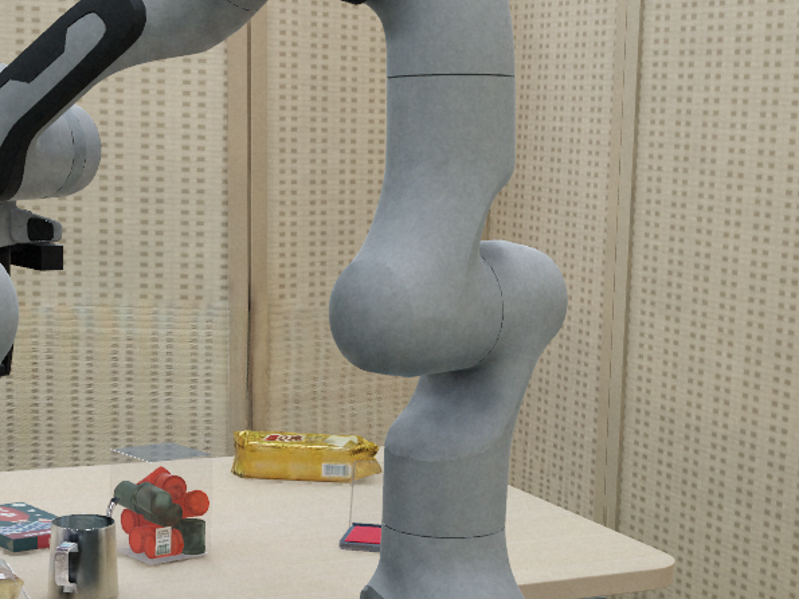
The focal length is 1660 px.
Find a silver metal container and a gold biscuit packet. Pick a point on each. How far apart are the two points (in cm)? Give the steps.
Silver metal container: at (79, 545), depth ~ 163.4 cm
Gold biscuit packet: at (284, 446), depth ~ 221.5 cm
Gap in the image plane ~ 17.1 cm
Depth gap = 221.5 - 163.4 = 58.1 cm
Straight-line distance = sqrt(gap in the image plane**2 + depth gap**2) = sqrt(17.1**2 + 58.1**2) = 60.6 cm
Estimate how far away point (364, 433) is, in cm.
290.3
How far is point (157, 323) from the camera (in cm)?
266.7
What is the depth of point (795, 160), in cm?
220.5
